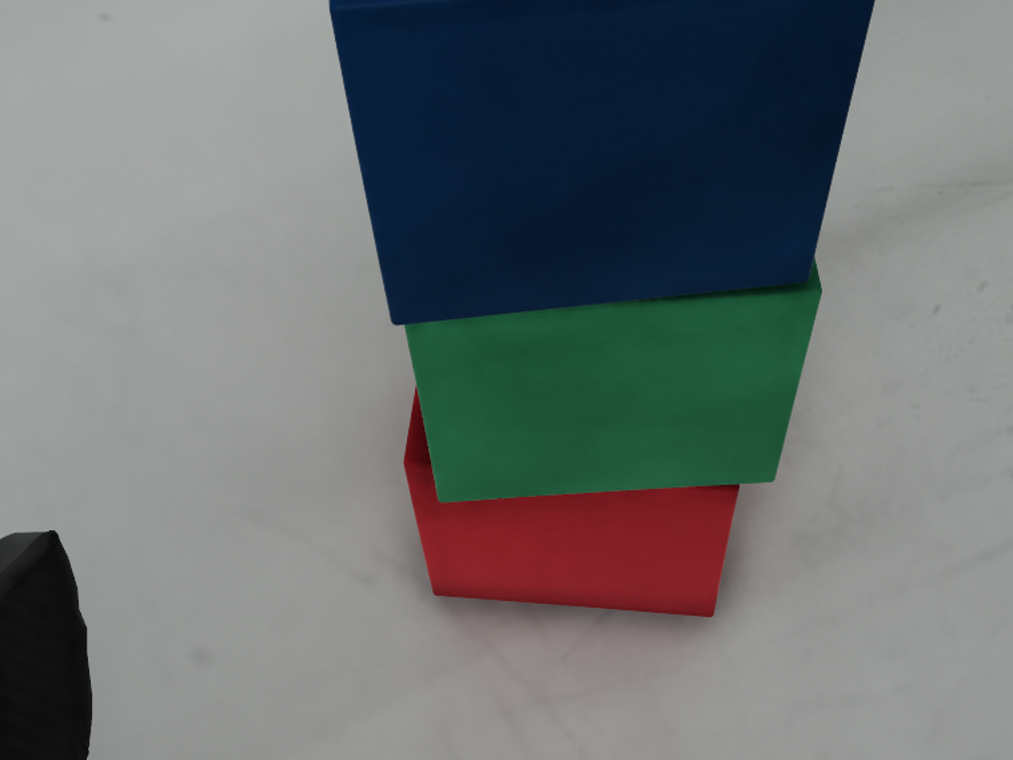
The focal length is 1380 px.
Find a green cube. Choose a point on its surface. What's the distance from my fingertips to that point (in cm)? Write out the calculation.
Where the fingertips would meet: at (601, 618), depth ≈ 11.8 cm
Green cube: at (714, 388), depth ≈ 17.9 cm
Ahead = object depth - fingertip depth = 17.9 - 11.8 = 6.1 cm
Right of the fingertips ≈ 1.7 cm
Down from the fingertips ≈ -1.4 cm
Straight-line distance = √(ahead² + right² + down²) = √(6.1² + 1.7² + (-1.4)²) = 6.5 cm
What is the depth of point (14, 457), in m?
0.26
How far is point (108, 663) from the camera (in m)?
0.24
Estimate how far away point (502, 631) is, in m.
0.24
